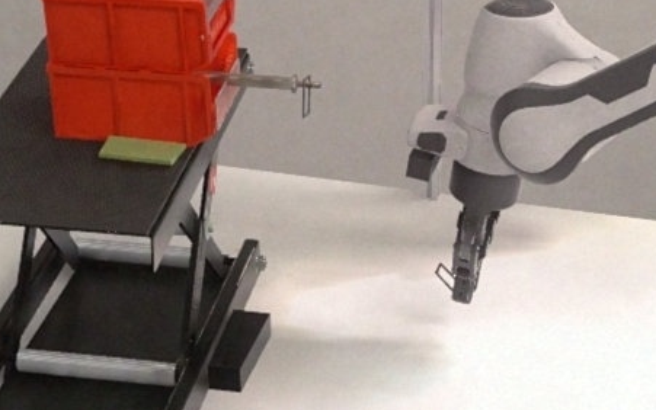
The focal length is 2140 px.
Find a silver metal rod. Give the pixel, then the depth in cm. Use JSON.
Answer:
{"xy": [282, 85], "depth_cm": 209.0}

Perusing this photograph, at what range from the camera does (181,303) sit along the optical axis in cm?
235.6

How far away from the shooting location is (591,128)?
2006 millimetres

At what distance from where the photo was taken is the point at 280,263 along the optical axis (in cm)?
244.2

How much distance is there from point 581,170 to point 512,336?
59.94 inches

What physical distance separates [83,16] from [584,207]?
191.3 centimetres

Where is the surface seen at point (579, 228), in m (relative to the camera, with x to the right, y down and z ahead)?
(0.296, 0.028, 2.507)

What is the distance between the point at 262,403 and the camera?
86.26 inches

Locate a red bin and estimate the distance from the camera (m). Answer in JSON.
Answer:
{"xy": [118, 25], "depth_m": 2.043}

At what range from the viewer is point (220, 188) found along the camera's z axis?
8.550ft

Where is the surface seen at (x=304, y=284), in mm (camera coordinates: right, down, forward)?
(-26, 89, 2402)

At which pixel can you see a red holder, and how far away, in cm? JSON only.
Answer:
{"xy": [188, 103], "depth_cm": 206.4}

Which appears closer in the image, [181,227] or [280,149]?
[181,227]

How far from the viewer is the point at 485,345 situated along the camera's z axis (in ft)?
7.495

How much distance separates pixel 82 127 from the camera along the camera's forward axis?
2.104m

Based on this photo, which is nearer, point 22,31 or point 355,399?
point 355,399

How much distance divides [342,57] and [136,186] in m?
1.818

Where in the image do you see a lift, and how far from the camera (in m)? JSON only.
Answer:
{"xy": [144, 301], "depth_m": 2.359}

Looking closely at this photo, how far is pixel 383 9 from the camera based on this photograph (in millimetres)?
3750

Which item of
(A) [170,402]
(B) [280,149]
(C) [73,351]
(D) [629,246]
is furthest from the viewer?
(B) [280,149]

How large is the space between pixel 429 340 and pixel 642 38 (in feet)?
4.836
